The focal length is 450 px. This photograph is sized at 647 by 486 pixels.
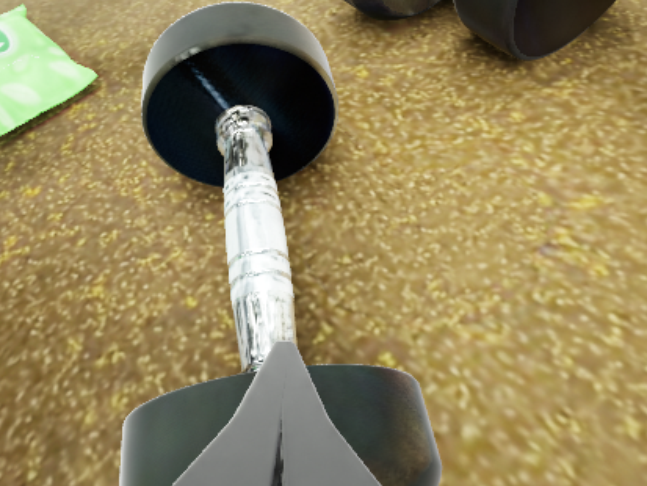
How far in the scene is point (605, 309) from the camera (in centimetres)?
24.9

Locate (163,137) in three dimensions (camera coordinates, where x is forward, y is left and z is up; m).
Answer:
(0.248, 0.091, 0.060)

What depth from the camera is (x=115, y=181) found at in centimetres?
30.2

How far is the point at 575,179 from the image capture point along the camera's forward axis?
295 mm

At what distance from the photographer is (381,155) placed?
1.013ft

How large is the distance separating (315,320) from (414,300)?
0.06 meters

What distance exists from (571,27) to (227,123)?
0.27 metres

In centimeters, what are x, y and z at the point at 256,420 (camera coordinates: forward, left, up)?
(6.9, 1.1, -2.7)

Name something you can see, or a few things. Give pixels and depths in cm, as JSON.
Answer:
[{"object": "small black dumbbell", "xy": [237, 108], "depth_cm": 23.9}]

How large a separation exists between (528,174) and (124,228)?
0.853 ft

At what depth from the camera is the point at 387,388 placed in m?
0.14

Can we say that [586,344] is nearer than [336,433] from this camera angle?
No

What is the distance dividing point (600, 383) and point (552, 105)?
19.4 centimetres

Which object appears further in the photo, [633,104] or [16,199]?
[633,104]

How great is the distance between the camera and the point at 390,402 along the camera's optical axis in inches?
5.39

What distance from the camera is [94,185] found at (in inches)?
11.81

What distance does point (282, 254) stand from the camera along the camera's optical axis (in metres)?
0.20

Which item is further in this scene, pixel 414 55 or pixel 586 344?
pixel 414 55
